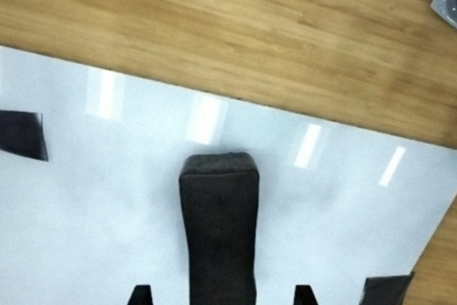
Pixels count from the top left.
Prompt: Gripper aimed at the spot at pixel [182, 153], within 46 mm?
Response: no

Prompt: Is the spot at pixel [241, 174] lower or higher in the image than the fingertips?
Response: higher

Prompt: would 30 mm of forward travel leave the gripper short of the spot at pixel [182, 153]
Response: yes

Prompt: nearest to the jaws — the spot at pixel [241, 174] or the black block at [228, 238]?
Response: the black block at [228, 238]

